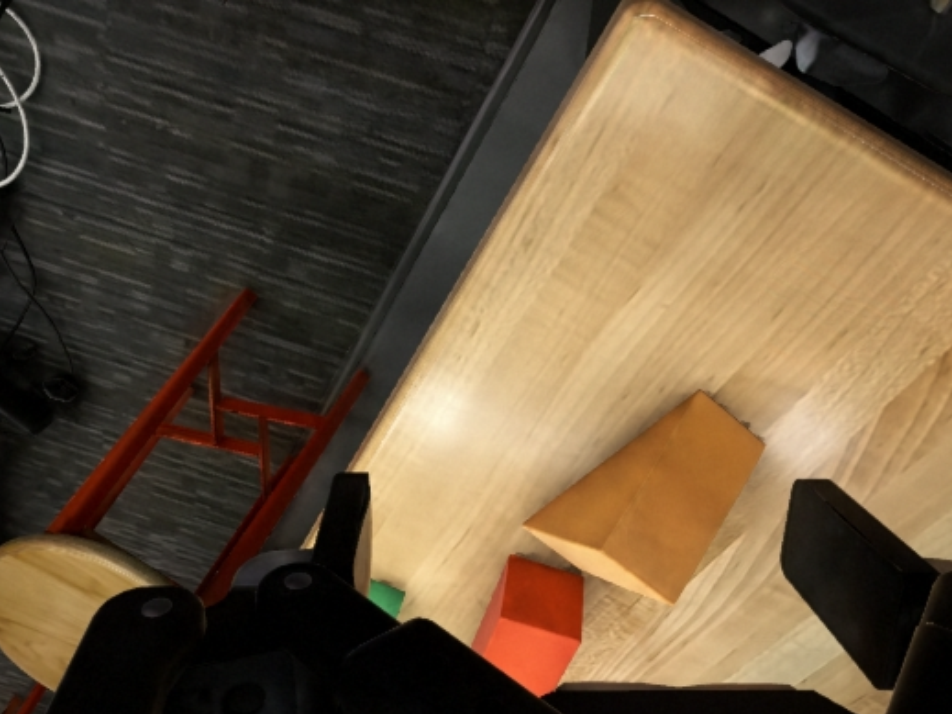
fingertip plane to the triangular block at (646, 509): 96 mm
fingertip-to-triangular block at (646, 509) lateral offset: 49 mm to the right
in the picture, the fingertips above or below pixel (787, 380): below
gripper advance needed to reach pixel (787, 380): 112 mm
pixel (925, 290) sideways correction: 136 mm to the right
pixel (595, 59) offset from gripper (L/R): 23 mm to the right
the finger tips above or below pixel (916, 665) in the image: above
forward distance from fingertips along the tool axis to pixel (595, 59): 106 mm
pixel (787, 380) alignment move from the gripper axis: 103 mm to the right, then 13 mm down
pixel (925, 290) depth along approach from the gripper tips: 95 mm
